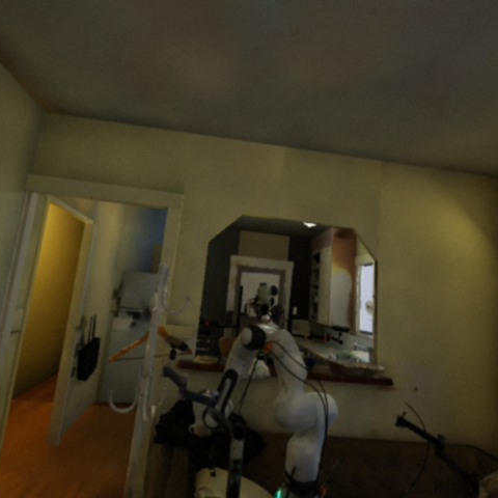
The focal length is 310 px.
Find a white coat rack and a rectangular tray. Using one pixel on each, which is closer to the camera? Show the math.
White coat rack: pixel (145, 374), depth ≈ 140.3 cm
Rectangular tray: pixel (355, 371), depth ≈ 185.8 cm
Compare the depths: 140.3 < 185.8
Closer to the camera: white coat rack
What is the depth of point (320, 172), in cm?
217.3
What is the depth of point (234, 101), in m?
1.720
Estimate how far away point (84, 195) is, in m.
1.970
